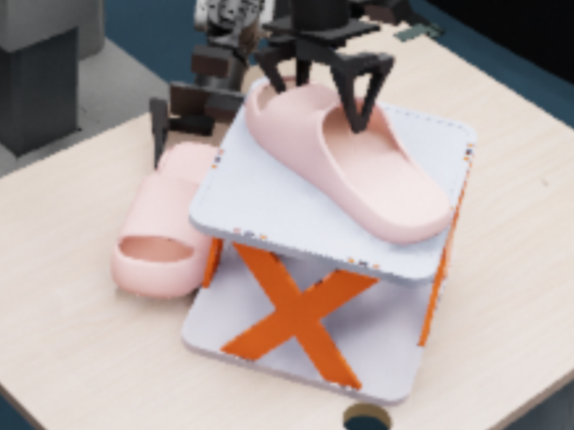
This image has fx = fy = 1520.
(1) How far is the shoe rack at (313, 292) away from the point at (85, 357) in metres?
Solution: Around 0.25 m
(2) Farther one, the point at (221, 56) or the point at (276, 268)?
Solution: The point at (221, 56)
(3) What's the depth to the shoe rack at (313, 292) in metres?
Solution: Around 1.44 m
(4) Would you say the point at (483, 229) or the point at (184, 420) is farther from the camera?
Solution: The point at (483, 229)
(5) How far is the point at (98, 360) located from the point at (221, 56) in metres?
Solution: Around 0.39 m
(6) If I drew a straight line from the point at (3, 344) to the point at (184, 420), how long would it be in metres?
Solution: Around 0.21 m
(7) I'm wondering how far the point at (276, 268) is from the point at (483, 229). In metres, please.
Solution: Around 0.38 m
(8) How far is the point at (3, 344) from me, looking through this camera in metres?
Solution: Around 1.52 m
